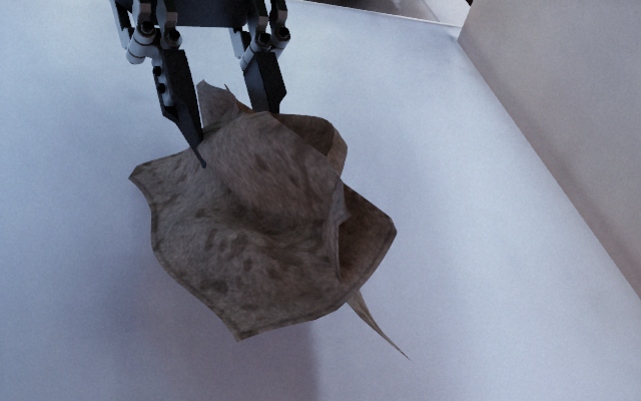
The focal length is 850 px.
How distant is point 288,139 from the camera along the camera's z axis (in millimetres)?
334

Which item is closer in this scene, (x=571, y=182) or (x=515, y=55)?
(x=571, y=182)

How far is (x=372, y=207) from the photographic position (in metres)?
0.308

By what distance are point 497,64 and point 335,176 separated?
1.251 ft

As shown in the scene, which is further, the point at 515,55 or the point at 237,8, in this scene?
the point at 515,55

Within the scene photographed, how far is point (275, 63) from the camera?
441mm

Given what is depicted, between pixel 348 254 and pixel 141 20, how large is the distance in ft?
0.581

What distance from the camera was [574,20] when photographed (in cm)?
57.7

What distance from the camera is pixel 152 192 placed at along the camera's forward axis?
1.435ft

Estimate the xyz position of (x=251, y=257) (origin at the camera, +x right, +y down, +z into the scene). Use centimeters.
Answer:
(-2.6, 2.2, 32.7)

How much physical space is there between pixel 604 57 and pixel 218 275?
1.070ft

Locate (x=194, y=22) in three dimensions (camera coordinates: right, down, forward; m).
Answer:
(-0.067, -0.095, 0.455)

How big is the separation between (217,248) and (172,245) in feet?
0.123

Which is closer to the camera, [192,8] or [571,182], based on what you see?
[192,8]

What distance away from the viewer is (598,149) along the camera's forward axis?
1.786ft

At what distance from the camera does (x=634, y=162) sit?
51.2 centimetres

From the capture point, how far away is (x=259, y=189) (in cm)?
35.5
